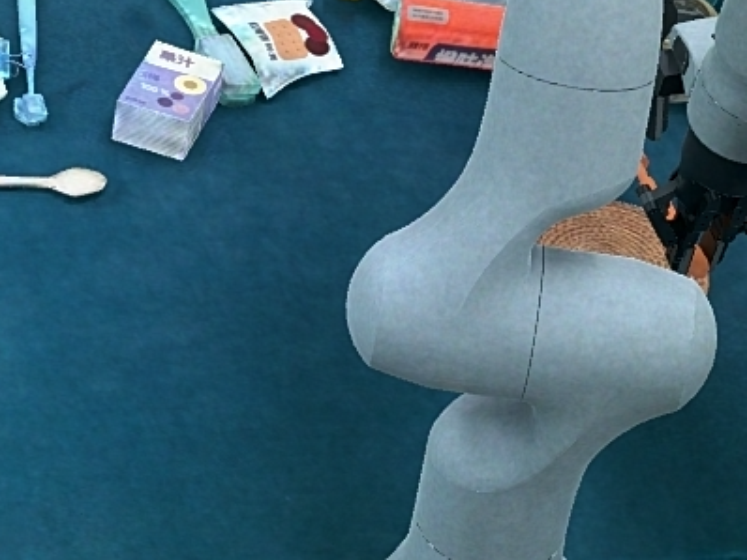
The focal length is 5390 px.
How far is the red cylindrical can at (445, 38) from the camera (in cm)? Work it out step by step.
Physical size ≈ 5.3 cm
Opposite edges: (442, 63), (451, 0)
Size in the image = √((451 - 442)² + (63 - 0)²) = 64 px
Distance = focal length · physical size / size in the image = 5390 · 5.3 / 64 = 446.4 cm
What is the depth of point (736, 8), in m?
3.95
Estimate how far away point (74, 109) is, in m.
4.41
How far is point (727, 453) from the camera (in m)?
4.17
